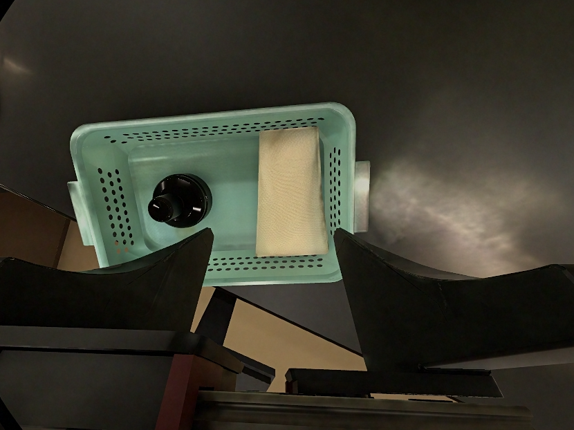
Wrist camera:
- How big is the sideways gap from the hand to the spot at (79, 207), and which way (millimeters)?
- 202 mm left.
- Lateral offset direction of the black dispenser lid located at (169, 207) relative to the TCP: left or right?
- Left.
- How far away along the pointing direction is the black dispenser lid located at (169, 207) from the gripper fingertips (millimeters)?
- 48 mm.
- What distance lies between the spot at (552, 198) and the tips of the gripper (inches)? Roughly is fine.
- 14 in.
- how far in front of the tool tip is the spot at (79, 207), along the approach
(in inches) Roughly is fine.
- 2 in.
